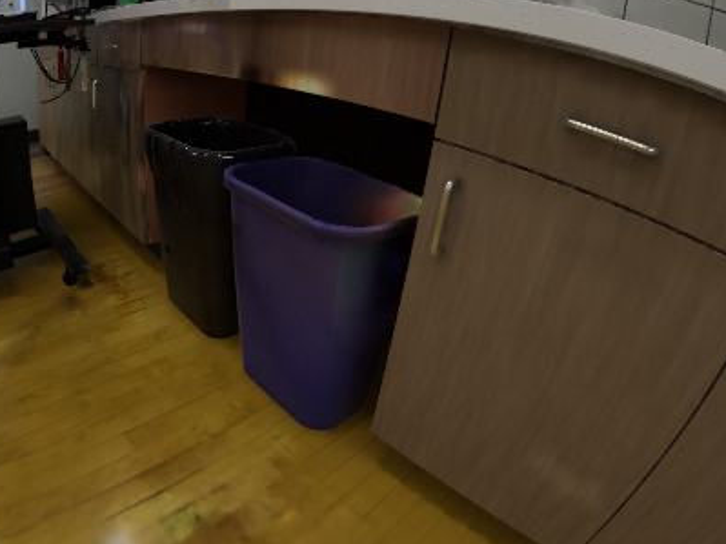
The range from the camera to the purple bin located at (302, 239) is 71.4cm.
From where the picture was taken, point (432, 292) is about 64.5cm away.
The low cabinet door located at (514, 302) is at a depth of 56.2cm.
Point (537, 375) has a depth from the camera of 56.5cm.
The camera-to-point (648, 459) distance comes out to 47.7cm.
